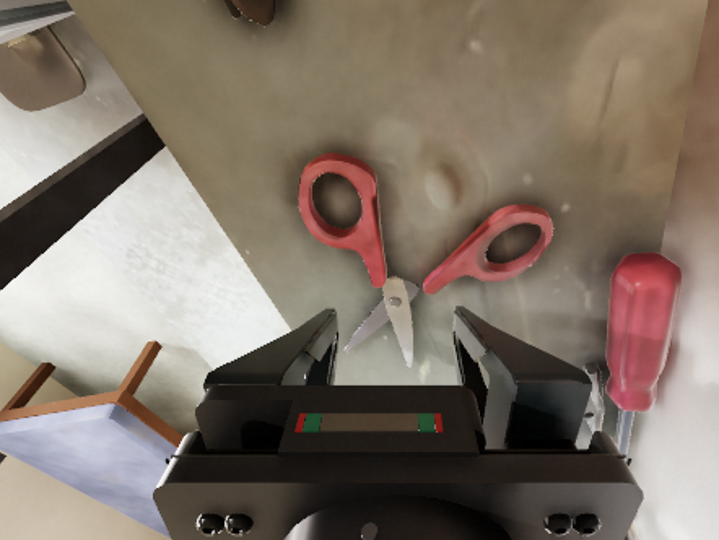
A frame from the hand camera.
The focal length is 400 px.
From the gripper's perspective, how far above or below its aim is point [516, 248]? Looks like 3.4 centimeters up.
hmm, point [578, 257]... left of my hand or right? Confirmed: right.
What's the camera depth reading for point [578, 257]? It's about 17.7 centimeters away.
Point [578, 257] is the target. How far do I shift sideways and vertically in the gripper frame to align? Move the gripper 8.1 centimeters right and 2.9 centimeters up.
